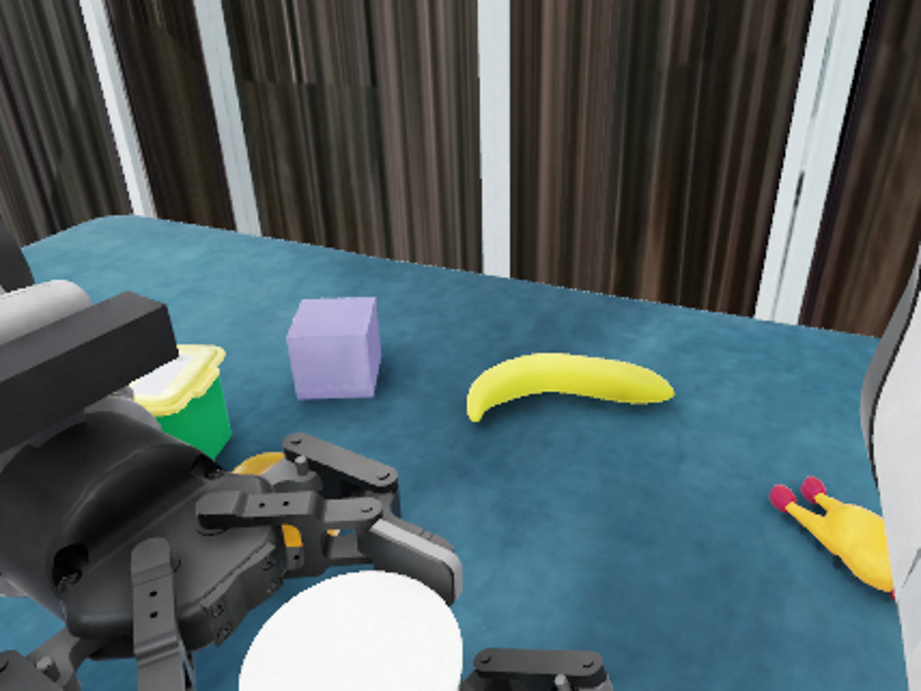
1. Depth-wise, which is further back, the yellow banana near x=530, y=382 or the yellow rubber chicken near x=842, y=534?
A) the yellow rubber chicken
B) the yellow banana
B
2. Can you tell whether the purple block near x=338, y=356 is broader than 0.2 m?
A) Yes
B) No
B
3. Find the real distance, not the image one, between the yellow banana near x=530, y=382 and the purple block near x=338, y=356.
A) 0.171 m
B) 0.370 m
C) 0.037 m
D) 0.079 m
A
